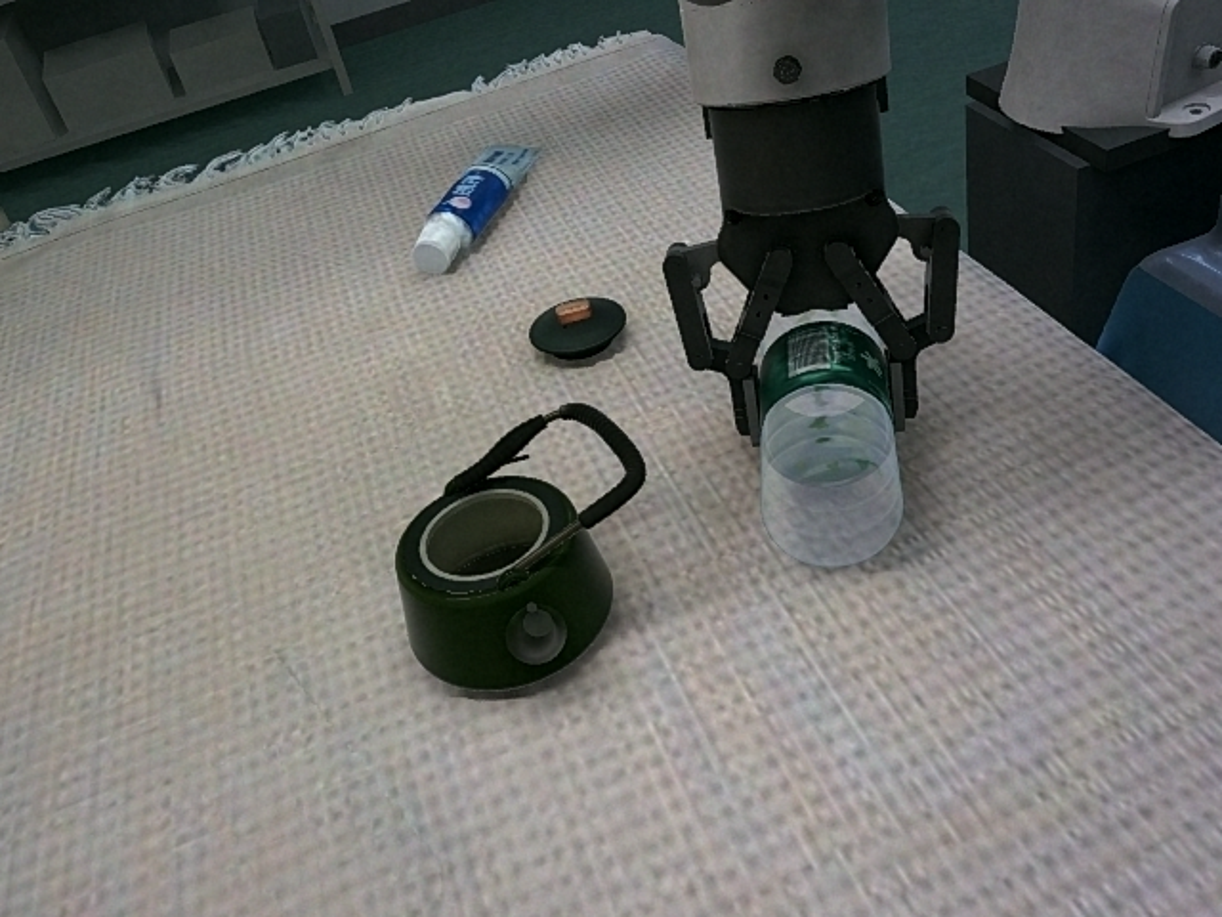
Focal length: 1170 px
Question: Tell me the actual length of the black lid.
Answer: 2.4 inches

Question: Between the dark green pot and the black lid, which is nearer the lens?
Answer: The dark green pot

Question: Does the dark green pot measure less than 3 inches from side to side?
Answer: No

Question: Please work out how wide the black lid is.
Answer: 1.5 inches

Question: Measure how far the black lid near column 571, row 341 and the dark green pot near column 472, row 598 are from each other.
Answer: 10.0 inches

